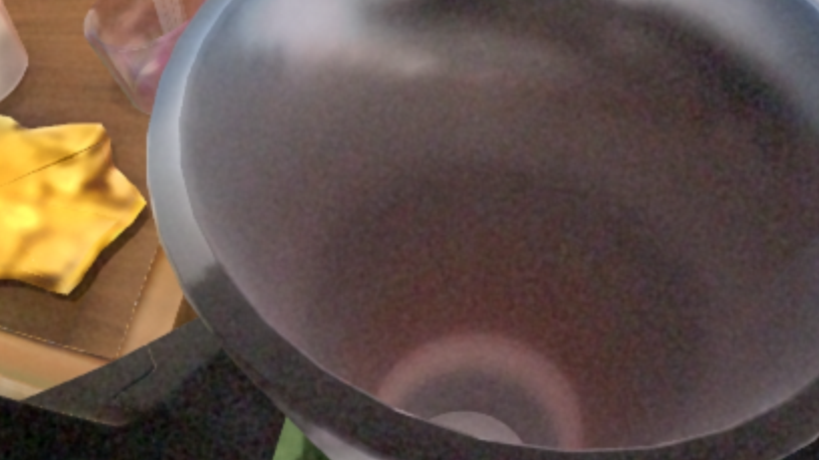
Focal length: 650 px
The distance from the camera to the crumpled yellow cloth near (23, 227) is twenty-three centimetres.
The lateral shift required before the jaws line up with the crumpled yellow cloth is eighteen centimetres to the left.
